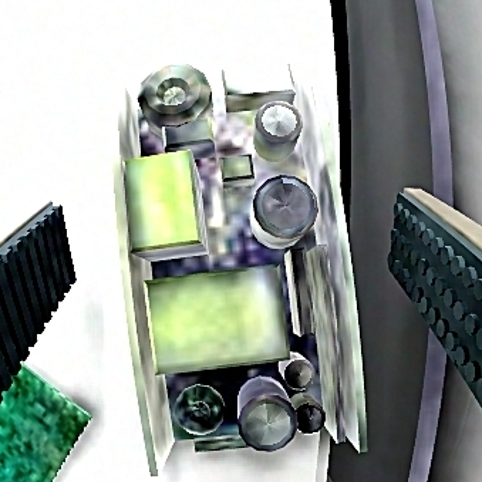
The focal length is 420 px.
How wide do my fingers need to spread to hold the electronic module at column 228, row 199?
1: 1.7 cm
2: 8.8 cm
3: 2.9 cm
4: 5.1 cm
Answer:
4: 5.1 cm
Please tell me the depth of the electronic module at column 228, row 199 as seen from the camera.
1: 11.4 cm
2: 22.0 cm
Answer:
1: 11.4 cm
